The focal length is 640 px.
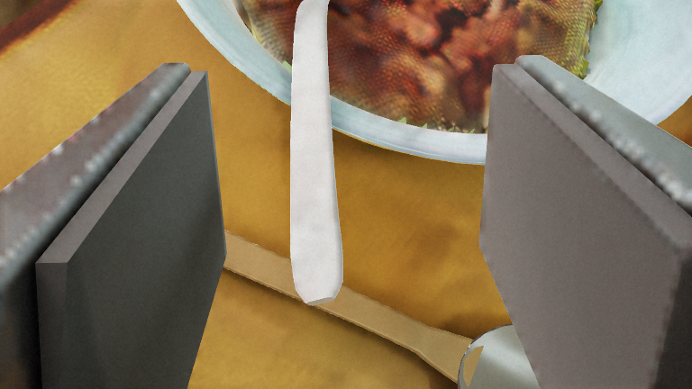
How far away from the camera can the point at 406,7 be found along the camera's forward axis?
8.10 inches

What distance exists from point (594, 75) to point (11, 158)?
7.39 inches

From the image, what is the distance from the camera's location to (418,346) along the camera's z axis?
0.173 meters

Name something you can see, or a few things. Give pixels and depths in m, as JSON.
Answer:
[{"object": "spoon", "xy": [311, 66], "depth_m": 0.153}]

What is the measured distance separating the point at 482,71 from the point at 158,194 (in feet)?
0.526

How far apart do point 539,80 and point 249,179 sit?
0.136 m

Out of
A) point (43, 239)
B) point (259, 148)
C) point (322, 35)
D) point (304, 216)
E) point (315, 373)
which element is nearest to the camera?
point (43, 239)

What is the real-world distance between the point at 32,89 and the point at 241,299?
9.7 cm

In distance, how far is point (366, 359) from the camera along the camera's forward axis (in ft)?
0.598

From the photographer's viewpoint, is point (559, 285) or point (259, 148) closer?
point (559, 285)

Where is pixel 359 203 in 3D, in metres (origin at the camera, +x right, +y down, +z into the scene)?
(0.004, 0.003, 0.203)

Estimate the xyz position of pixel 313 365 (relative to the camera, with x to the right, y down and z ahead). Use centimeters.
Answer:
(-0.9, 4.8, 17.9)

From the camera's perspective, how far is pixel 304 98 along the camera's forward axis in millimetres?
148

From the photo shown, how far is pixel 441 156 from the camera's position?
6.03 inches

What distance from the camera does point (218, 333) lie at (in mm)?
179

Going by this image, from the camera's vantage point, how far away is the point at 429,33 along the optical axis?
0.668 ft

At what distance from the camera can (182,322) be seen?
0.069 m

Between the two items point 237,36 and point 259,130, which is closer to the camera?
point 237,36
